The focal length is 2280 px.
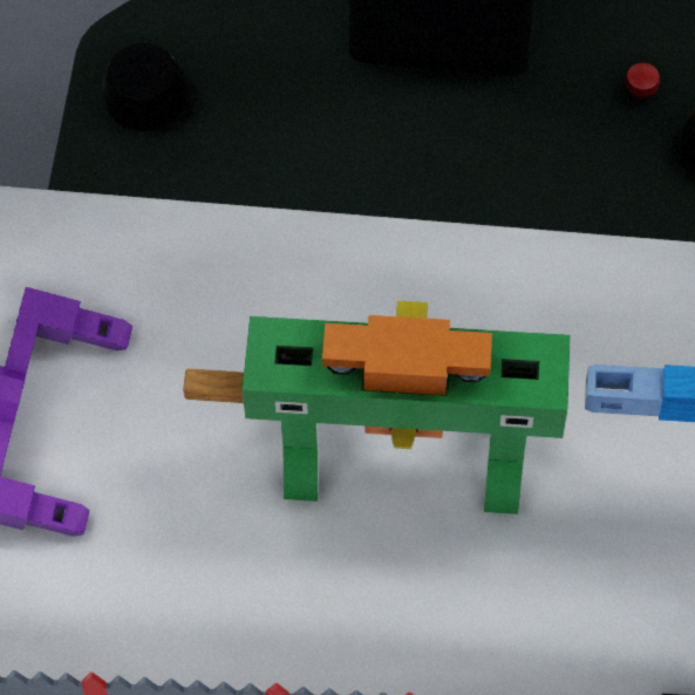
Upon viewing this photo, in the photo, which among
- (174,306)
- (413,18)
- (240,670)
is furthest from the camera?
(413,18)

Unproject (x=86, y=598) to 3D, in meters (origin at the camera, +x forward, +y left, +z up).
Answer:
(1.180, 0.136, -0.131)

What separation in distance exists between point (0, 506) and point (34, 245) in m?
0.173

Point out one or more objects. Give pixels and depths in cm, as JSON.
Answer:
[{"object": "purple bracket", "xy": [15, 509], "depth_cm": 118.1}]

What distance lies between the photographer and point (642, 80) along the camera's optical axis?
73.10 inches

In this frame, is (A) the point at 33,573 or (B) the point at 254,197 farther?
(B) the point at 254,197

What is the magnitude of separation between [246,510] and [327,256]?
161mm

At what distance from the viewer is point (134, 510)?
3.947 feet

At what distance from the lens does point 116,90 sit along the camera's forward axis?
1.843 meters

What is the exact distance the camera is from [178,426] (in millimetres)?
1226

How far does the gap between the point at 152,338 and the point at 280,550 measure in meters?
0.146

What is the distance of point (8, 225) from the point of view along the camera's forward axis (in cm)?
128.7

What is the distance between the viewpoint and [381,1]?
5.968ft

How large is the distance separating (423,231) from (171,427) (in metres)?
0.184

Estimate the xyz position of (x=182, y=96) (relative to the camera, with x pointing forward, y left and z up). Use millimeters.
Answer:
(1863, 135, 205)

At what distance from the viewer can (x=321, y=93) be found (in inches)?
74.14

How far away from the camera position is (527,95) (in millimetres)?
1880
